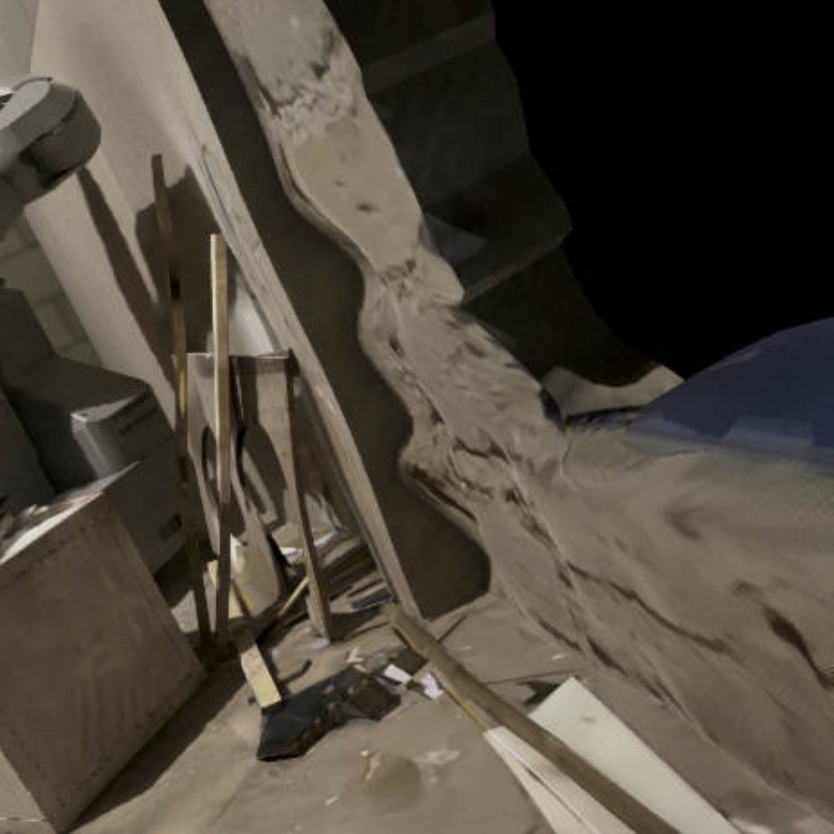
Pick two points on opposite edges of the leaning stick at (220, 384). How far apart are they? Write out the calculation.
Physical size ≈ 61.1 cm
Edge pixels: (219, 234), (223, 659)
Size in pixels = √((223 − 219)² + (659 − 234)²) = 425 px
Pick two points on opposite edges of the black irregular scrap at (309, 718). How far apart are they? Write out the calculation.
Physical size ≈ 16.3 cm
Edge pixels: (257, 746), (379, 681)
Size in pixels = √((379 − 257)² + (746 − 681)²) = 138 px
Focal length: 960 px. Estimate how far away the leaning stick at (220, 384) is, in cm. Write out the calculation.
Distance = focal length × physical size ÷ size in pixels = 960 × 61.1 ÷ 425 = 138.0 cm
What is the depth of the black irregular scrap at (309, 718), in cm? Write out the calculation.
Distance = focal length × physical size ÷ size in pixels = 960 × 16.3 ÷ 138 = 113.4 cm
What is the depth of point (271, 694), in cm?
118.1
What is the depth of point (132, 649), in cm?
129.1
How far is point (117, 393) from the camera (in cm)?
187.8
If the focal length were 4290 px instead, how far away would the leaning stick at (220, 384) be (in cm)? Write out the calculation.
Distance = focal length × physical size ÷ size in pixels = 4290 × 61.1 ÷ 425 = 616.8 cm
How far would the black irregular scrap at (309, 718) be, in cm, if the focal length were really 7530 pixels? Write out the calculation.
Distance = focal length × physical size ÷ size in pixels = 7530 × 16.3 ÷ 138 = 889.4 cm
